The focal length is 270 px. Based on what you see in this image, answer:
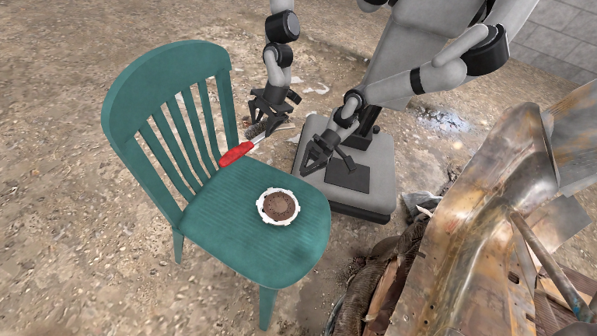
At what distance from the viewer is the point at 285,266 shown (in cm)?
70.7

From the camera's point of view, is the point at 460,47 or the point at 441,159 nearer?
the point at 460,47

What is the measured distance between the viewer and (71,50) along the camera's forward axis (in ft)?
5.404

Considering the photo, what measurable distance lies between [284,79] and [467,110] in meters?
1.978

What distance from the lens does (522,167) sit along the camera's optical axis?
2.447 ft

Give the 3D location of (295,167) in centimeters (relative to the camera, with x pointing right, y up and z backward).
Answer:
(-1.5, 0.2, -118.1)

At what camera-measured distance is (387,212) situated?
1157mm

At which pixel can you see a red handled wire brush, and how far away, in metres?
(256, 130), 0.734 metres

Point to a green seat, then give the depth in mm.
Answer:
[232, 237], 727 mm

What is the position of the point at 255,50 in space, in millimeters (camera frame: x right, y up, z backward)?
(-323, 876, -2023)

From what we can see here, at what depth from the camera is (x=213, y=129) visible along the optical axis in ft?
2.559

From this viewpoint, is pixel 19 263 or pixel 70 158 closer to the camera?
pixel 19 263

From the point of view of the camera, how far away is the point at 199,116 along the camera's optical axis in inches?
59.65

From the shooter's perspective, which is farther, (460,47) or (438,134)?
(438,134)

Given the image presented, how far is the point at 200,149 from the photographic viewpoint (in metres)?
0.769

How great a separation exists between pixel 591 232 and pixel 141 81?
2.273 meters

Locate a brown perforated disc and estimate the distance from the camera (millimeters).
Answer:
(281,209), 774 millimeters

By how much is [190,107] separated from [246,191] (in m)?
0.288

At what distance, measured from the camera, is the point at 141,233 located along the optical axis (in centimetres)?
107.7

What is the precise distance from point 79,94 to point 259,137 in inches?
52.55
